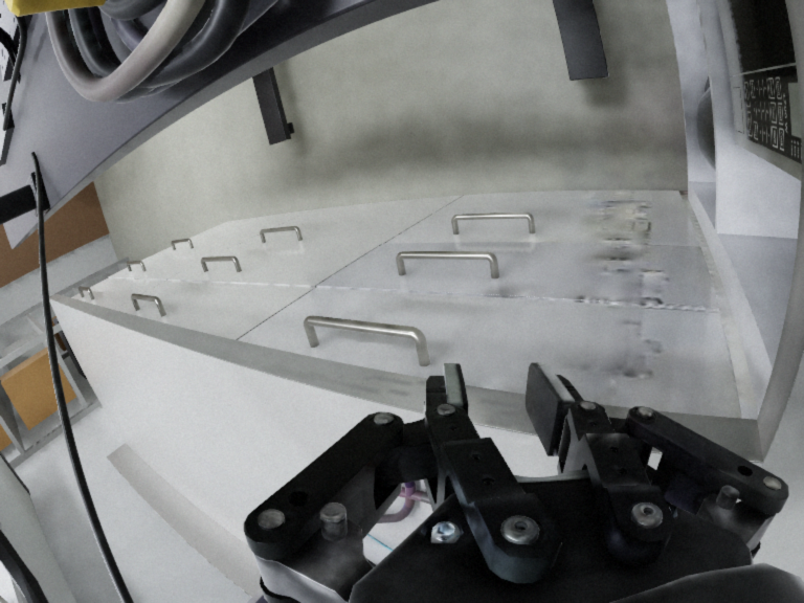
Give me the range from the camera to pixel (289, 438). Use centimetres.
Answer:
39
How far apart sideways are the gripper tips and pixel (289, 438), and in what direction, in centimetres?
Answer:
left 16
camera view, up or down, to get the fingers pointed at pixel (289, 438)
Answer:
down
